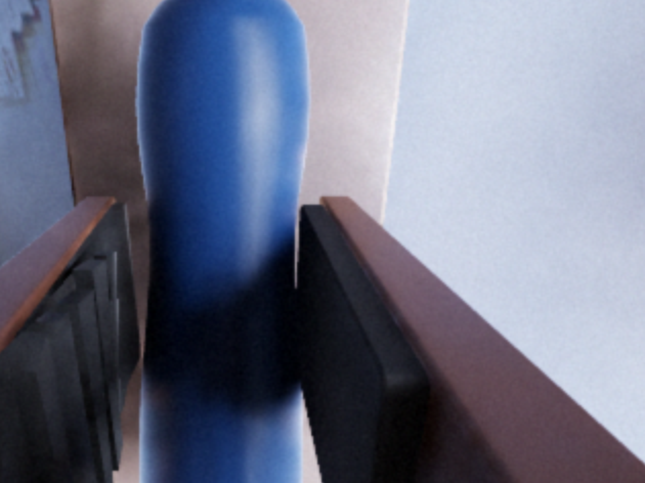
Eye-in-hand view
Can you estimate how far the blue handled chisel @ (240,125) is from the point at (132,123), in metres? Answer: ~0.040 metres
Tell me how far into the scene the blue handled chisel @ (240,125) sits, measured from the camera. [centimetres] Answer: ~4.3 centimetres
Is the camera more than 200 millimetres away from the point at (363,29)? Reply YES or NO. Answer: NO
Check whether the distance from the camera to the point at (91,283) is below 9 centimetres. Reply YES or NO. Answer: YES
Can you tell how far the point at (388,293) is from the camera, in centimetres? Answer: ~4.0 centimetres
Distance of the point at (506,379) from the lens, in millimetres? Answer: ~32 millimetres
